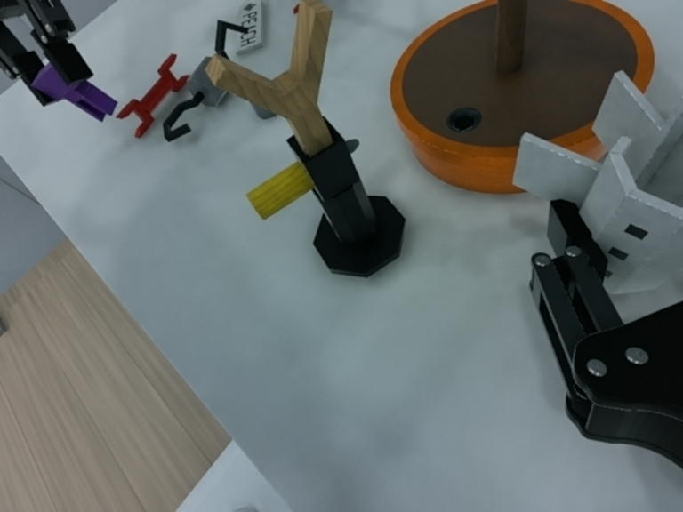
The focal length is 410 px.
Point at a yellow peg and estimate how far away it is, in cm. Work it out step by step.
Pixel: (266, 203)
Endpoints: (272, 177), (289, 204)
Size in the image = √((289 - 272)² + (204 - 177)²) = 32 px
Physical size ≈ 1.4 cm
Distance from the camera = focal length × physical size / size in the image = 410 × 1.4 / 32 = 17.9 cm
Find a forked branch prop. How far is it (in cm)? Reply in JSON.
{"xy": [308, 124], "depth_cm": 15.9}
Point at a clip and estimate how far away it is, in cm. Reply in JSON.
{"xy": [91, 103], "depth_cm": 28.5}
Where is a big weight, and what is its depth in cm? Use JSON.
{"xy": [196, 82], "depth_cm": 32.8}
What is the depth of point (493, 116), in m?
0.21
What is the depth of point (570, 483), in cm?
15.6
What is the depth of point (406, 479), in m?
0.17
